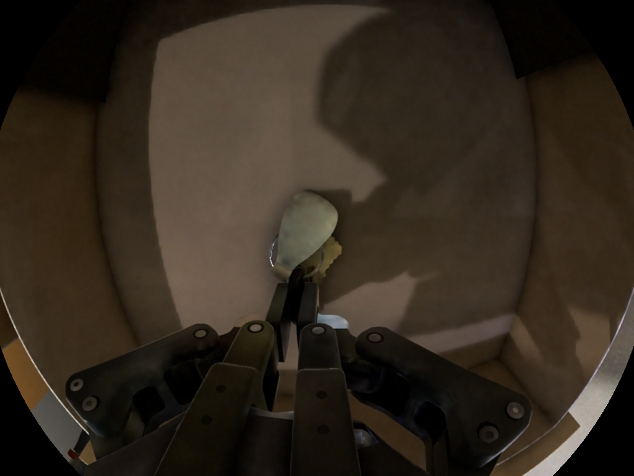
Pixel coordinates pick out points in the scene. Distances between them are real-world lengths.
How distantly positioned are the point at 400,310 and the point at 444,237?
51 mm

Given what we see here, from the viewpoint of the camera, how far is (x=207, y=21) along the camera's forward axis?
8.5 centimetres

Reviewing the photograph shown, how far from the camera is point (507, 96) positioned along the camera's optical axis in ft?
0.311

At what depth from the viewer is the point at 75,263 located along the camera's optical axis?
89 mm

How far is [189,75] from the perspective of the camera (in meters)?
0.095

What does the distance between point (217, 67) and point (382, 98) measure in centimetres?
9.1

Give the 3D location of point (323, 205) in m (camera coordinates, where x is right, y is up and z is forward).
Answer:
(0.003, 0.016, 0.110)

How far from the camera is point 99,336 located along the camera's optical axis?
10.0 centimetres

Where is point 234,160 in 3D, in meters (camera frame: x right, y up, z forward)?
(-0.042, 0.039, 0.108)

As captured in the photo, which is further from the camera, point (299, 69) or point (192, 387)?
point (299, 69)

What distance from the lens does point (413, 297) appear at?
0.416ft

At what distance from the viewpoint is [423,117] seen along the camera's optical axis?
10.2cm

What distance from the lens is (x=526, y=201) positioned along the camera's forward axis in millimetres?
112

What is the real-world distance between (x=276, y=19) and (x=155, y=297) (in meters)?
0.190

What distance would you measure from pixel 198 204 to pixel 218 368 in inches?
3.63

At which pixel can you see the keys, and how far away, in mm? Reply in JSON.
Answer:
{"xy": [298, 234], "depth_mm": 108}
